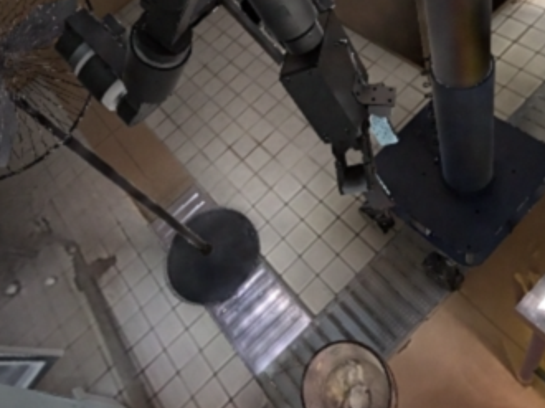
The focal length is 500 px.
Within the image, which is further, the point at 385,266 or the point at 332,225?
the point at 332,225

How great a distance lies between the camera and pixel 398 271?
1.911 metres

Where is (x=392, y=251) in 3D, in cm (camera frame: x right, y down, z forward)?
(45.7, 17.3, 194.6)

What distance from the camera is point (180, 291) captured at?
2.159 m

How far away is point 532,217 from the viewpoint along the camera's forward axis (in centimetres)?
181.8

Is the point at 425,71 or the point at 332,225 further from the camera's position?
the point at 332,225

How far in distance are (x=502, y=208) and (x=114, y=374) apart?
1597 mm

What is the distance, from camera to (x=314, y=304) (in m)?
1.968

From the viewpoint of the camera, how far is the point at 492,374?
1.675m

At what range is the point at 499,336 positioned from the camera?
170.9 cm

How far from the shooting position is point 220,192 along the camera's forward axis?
7.660 feet

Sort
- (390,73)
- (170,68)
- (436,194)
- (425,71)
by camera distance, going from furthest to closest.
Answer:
1. (390,73)
2. (436,194)
3. (425,71)
4. (170,68)

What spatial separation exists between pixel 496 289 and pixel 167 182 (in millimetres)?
1510

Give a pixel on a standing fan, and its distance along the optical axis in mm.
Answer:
[228,237], 2162 mm

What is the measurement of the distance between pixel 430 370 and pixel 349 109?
1490mm

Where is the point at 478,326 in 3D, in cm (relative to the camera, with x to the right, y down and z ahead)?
(69.2, 40.0, 174.3)

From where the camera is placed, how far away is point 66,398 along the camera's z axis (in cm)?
173.1

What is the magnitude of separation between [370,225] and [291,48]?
63.01 inches

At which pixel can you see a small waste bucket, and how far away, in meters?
[322,360], 1.638 meters
